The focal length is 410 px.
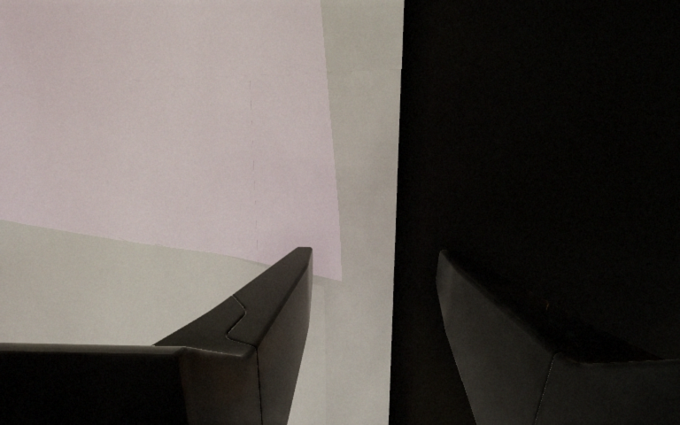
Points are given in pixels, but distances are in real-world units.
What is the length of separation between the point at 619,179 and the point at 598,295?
0.103 feet

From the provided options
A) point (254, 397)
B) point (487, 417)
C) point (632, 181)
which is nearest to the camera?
point (254, 397)

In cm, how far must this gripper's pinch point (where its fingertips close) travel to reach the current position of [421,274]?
2.4

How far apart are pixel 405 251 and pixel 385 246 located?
0.41 inches

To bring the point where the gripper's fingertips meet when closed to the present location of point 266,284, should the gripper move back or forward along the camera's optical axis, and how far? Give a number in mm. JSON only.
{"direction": "back", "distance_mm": 30}

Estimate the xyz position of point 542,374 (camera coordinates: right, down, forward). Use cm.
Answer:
(3.1, 2.5, 6.3)

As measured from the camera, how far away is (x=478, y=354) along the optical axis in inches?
3.33

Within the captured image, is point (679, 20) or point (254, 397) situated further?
point (679, 20)

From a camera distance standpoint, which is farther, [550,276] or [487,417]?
[550,276]

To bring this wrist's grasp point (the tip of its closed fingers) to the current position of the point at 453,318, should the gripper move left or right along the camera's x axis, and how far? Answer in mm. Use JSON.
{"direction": "right", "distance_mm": 17}

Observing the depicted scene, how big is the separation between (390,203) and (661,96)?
69 mm

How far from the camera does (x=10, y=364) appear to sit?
0.037 metres

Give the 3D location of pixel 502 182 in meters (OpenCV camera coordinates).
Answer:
(0.045, -0.008, 0.114)

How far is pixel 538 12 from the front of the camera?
10.3 cm

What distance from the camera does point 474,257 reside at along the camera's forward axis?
12.2 centimetres

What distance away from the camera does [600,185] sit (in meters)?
0.105

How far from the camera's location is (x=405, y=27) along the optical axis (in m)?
0.116

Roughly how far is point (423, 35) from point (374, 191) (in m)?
0.046

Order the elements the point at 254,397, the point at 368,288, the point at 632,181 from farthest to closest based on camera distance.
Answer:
the point at 368,288
the point at 632,181
the point at 254,397

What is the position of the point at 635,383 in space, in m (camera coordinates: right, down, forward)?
(0.033, 0.019, 0.046)

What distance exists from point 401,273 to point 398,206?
0.022m

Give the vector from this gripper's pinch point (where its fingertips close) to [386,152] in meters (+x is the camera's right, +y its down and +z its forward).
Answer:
(0.004, -0.032, 0.004)

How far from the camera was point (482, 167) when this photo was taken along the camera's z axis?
0.116 meters

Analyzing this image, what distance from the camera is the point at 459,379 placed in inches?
5.19

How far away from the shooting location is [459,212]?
0.121 metres

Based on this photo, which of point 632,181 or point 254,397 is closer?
point 254,397

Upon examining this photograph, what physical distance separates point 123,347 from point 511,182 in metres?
0.103
